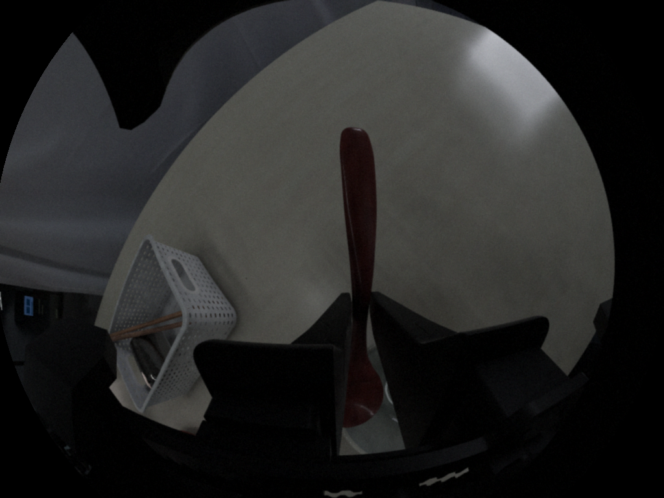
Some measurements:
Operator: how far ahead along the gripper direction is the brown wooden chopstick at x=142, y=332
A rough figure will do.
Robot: 0.09 m or so.
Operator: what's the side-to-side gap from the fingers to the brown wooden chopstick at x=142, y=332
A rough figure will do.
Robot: Should be 0.28 m left.
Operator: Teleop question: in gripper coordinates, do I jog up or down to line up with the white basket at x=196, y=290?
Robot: Go down.
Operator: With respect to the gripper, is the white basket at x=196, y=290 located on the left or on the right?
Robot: Left, that's it.
